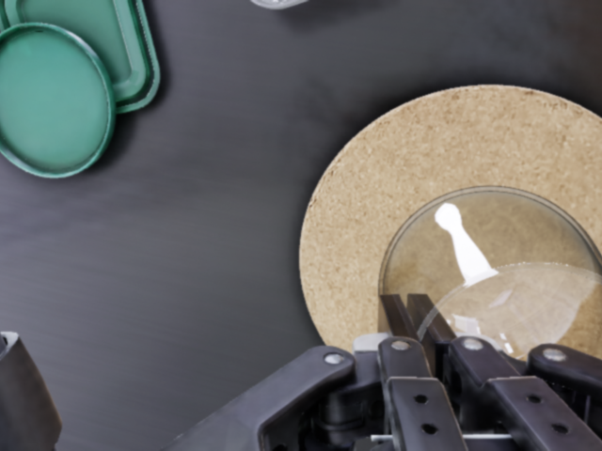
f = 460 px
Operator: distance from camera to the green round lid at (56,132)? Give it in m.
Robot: 0.269 m
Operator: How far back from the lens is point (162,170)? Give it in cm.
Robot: 27.1 cm
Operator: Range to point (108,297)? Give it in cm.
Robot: 30.0 cm
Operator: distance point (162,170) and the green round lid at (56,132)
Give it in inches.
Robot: 2.6 in
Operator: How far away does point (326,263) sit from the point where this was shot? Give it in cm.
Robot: 25.3 cm
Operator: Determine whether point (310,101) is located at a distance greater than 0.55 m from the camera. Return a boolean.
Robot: False
